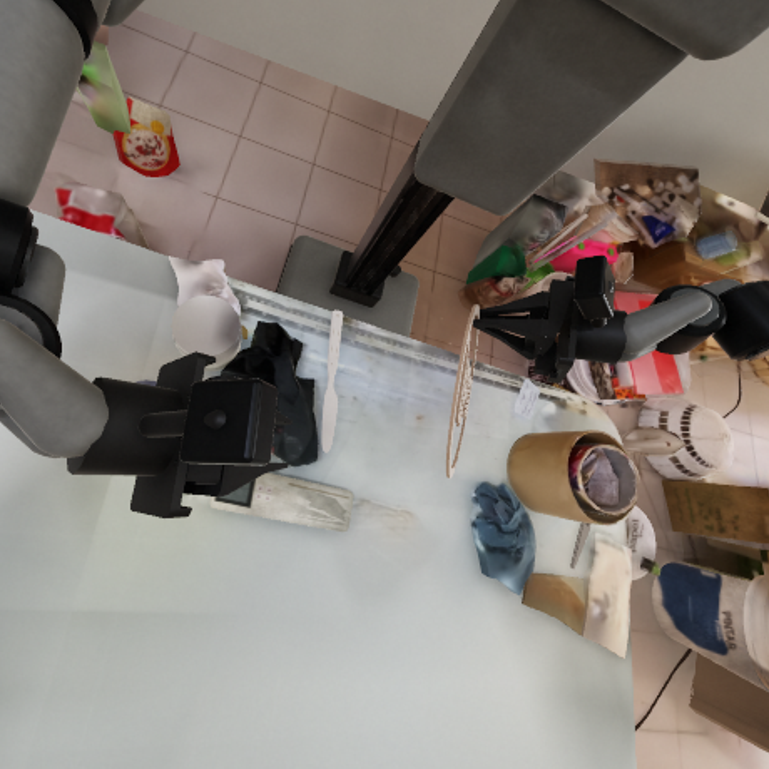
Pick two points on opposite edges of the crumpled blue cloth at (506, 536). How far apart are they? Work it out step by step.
Physical size: about 8.6 cm
Opposite edges: (474, 543), (534, 531)
Size in the image = sqrt((534 - 474)^2 + (543 - 531)^2) = 61 px
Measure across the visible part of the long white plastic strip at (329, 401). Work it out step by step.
Physical size: about 19.0 cm
Opposite edges: (327, 452), (335, 311)
Size in the image = sqrt((335 - 327)^2 + (452 - 311)^2) = 141 px
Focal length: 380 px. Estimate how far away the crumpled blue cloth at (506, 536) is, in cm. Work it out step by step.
Depth = focal length * physical size / size in the image = 380 * 8.6 / 61 = 53.6 cm
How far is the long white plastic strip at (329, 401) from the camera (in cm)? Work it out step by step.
Depth = focal length * physical size / size in the image = 380 * 19.0 / 141 = 51.2 cm
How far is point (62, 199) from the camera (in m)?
0.971
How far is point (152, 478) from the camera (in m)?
0.246
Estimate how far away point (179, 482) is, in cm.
22.5
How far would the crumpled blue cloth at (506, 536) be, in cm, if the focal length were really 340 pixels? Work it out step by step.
Depth = focal length * physical size / size in the image = 340 * 8.6 / 61 = 47.9 cm
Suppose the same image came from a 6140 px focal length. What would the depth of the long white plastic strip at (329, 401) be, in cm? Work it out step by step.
Depth = focal length * physical size / size in the image = 6140 * 19.0 / 141 = 827.4 cm
